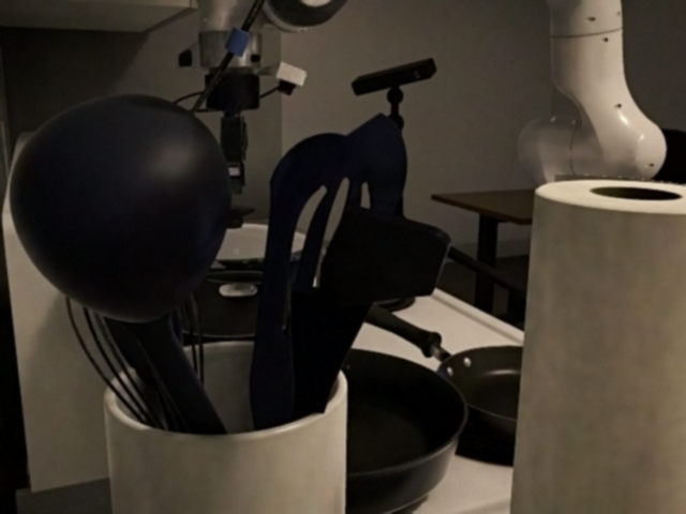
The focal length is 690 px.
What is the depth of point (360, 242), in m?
0.239
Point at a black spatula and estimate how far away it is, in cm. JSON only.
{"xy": [338, 313], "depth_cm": 28.6}
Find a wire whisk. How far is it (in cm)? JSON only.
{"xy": [98, 316], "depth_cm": 30.5}
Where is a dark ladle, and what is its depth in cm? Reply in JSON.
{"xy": [135, 161], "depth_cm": 22.5}
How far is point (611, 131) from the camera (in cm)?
109.9
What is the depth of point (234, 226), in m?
0.979
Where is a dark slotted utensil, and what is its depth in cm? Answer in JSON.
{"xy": [325, 161], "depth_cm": 36.4}
